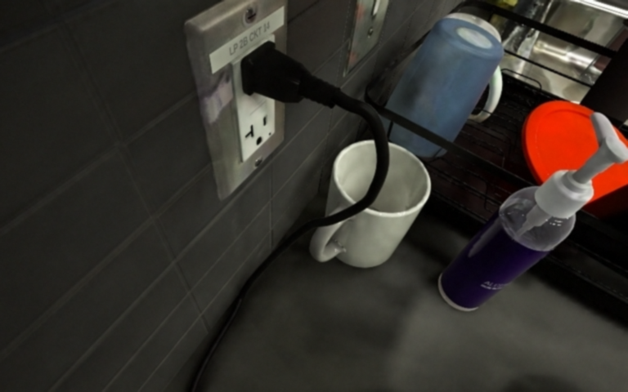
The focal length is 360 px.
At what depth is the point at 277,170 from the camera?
0.934ft

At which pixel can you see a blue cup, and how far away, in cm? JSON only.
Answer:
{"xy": [445, 102], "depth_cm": 35.1}

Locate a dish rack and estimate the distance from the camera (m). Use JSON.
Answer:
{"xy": [510, 177], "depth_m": 0.306}

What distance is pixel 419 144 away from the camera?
387mm

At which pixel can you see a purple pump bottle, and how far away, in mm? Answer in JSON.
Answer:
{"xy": [496, 243], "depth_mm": 275}

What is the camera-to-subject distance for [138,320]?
20.7 centimetres

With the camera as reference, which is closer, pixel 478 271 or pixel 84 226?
pixel 84 226

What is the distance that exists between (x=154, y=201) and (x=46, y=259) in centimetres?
4.9

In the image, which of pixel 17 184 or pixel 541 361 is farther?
pixel 541 361

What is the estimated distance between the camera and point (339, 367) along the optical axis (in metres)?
0.32

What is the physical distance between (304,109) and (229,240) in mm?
114

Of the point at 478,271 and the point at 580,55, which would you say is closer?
the point at 478,271

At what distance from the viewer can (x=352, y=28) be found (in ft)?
0.92

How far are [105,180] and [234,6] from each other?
87 millimetres

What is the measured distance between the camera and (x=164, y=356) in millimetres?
264

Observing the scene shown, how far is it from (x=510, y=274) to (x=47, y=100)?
1.025 ft

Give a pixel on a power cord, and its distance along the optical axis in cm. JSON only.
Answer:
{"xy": [351, 107], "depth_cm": 16.0}

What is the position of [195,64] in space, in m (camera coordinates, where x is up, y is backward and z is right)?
(0.054, -0.146, -0.048)

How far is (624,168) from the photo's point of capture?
0.40 metres

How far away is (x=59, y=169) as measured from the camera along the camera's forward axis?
0.12 meters

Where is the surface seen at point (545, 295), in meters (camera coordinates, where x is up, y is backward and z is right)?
(-0.105, -0.378, 0.244)
